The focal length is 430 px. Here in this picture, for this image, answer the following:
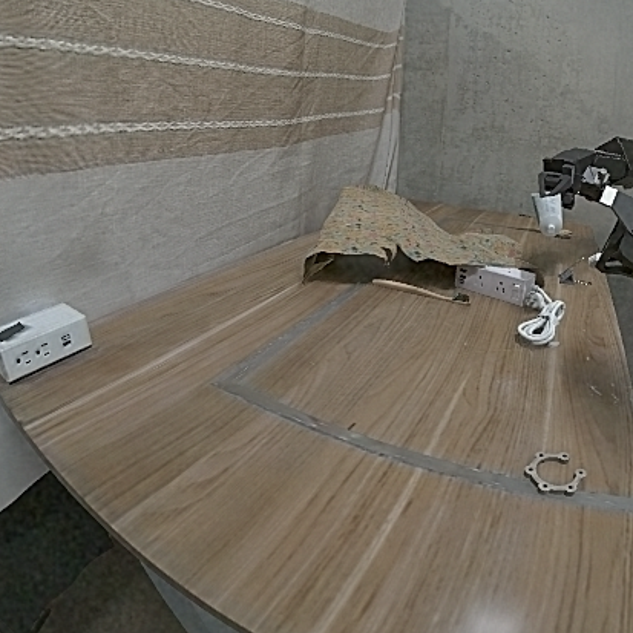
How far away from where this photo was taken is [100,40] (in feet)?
1.49

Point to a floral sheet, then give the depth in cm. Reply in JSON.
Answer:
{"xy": [357, 210], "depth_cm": 94.0}

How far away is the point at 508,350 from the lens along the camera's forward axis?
0.56 m

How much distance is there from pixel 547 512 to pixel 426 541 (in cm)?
10.8

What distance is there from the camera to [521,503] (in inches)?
12.77

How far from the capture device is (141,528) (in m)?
0.31

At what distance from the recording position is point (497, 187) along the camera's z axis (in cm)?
138.0

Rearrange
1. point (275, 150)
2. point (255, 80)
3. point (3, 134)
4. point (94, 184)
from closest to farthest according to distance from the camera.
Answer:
point (3, 134)
point (94, 184)
point (255, 80)
point (275, 150)

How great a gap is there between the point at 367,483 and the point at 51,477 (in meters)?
0.59

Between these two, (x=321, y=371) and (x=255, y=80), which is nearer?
(x=321, y=371)

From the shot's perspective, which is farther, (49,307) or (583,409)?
(49,307)

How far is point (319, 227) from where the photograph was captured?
1160mm

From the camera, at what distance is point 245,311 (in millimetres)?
679

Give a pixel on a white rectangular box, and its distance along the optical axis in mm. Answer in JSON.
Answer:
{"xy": [491, 282], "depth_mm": 716}

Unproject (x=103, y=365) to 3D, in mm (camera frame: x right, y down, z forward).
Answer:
(-275, 76, 515)

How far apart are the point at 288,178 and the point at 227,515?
0.79m

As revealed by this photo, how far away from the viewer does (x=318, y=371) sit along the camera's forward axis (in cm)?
53.3

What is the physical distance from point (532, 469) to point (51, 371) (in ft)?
1.81

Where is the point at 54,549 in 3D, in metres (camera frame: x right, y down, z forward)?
(-0.492, 0.456, 0.630)
